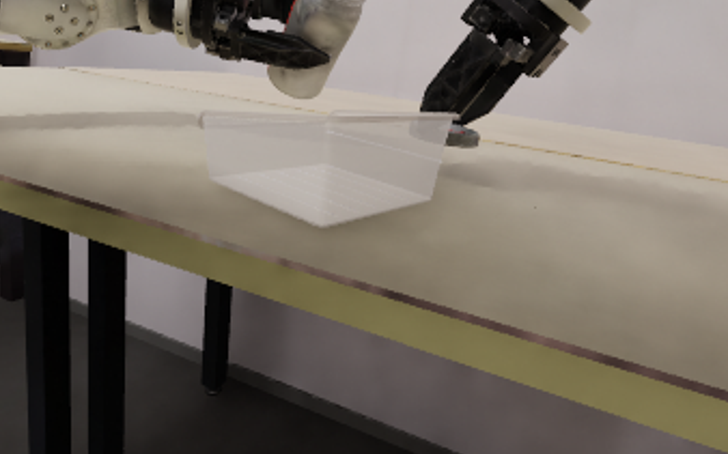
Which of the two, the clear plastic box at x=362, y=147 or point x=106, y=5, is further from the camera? Point x=106, y=5.
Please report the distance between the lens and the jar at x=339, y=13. 36.0 centimetres.
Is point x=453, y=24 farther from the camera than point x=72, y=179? Yes.
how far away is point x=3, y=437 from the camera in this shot 114.9 centimetres.
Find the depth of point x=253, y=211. 23.4 centimetres.
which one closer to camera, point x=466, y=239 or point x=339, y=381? Point x=466, y=239.
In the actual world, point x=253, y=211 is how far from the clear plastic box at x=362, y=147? 5.9 centimetres.
